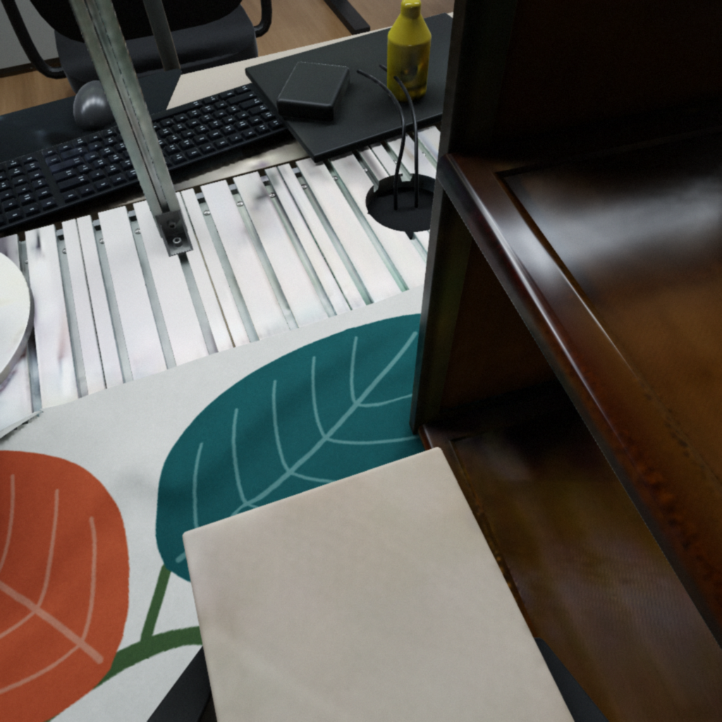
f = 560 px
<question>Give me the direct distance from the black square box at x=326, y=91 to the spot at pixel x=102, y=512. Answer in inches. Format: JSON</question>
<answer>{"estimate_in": 22.1}</answer>
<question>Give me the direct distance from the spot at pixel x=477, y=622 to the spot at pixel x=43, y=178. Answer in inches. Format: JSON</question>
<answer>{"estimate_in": 29.8}</answer>
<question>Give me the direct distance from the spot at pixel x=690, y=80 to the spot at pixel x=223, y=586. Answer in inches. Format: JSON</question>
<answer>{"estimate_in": 11.8}</answer>
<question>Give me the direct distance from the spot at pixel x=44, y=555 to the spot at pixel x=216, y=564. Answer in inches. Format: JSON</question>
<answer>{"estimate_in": 15.8}</answer>
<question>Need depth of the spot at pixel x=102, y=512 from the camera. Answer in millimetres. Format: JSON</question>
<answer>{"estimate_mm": 437}</answer>
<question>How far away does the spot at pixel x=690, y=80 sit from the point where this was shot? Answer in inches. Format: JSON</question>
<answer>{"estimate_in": 10.4}</answer>
